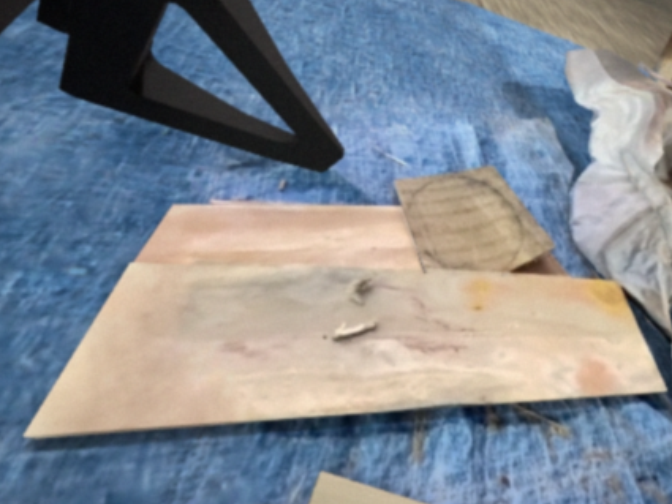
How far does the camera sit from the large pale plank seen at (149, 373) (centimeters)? 34.6
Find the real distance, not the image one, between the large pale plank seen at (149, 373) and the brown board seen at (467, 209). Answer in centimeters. 39.4
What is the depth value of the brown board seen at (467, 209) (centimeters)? 48.2
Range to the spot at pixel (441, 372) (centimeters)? 35.2
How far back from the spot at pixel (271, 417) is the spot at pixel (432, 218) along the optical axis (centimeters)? 13.8
